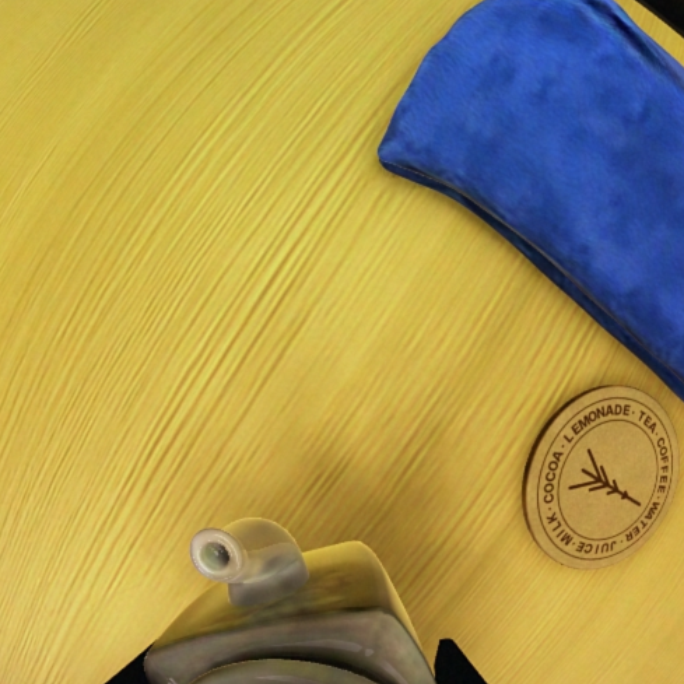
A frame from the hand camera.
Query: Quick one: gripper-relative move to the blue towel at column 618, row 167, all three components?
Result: 13 centimetres to the right, then 14 centimetres up, then 11 centimetres forward
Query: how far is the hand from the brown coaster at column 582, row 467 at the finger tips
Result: 15 centimetres
